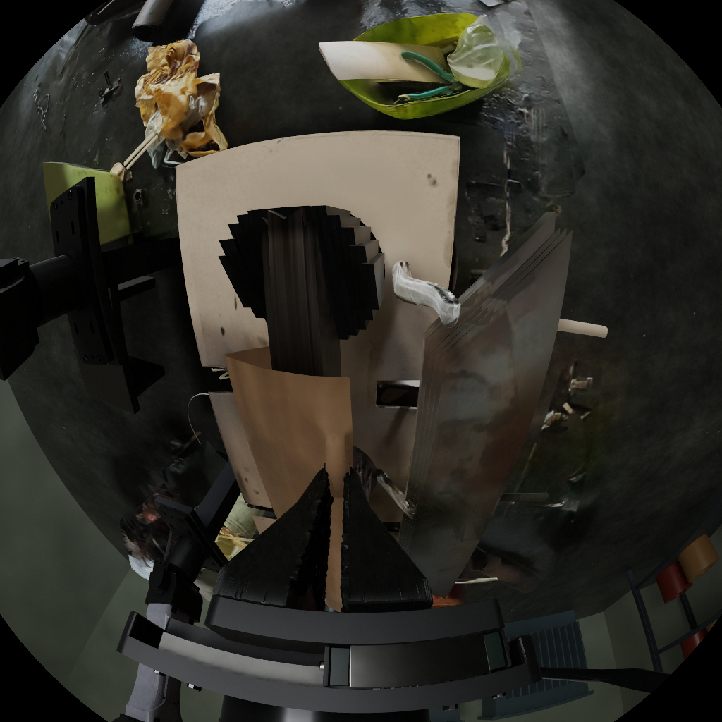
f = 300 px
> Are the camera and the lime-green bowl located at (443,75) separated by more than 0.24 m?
yes
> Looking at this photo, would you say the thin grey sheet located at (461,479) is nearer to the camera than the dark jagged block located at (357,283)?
no
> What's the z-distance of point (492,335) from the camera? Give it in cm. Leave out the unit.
16.8
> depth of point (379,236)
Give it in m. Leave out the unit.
0.192
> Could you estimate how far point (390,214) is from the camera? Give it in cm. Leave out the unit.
18.5
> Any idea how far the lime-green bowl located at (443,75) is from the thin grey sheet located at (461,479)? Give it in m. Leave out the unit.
0.636
